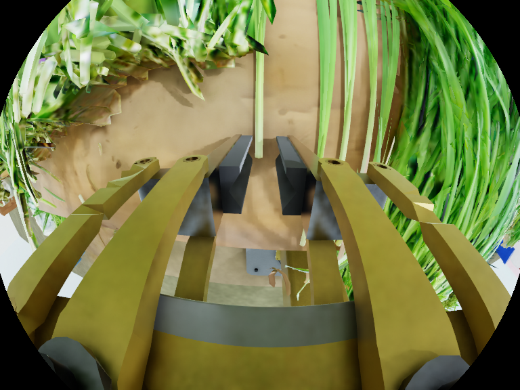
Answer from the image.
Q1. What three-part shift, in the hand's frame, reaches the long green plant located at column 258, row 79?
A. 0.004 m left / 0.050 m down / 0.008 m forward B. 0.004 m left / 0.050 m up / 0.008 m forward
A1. B

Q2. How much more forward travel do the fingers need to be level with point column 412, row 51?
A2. 0.006 m

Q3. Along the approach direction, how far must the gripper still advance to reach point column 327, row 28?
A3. 0.008 m

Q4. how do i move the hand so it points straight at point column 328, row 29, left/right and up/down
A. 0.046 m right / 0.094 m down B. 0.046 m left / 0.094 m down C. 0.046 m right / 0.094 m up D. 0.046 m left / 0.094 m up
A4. C

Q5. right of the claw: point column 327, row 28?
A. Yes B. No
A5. A

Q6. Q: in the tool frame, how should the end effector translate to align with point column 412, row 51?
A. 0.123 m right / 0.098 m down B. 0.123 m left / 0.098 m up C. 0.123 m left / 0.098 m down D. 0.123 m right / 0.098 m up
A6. D

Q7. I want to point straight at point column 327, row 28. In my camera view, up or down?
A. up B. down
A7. A

